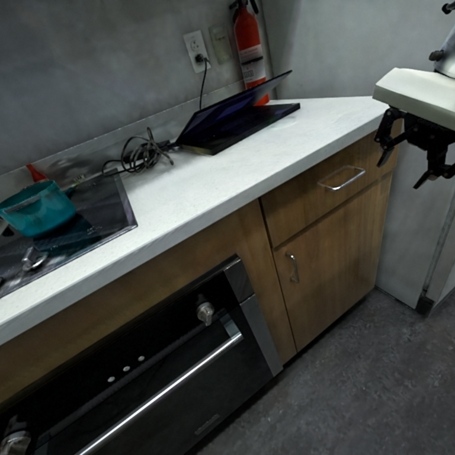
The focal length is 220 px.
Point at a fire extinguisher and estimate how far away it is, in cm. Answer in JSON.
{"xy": [244, 37], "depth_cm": 77.1}
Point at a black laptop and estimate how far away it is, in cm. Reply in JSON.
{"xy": [198, 135], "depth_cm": 71.7}
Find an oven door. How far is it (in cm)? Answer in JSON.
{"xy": [195, 382], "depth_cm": 55.6}
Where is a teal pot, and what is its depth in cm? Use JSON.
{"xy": [42, 205], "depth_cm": 43.2}
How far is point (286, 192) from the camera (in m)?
0.467
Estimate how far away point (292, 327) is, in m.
0.752
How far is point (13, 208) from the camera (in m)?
0.394
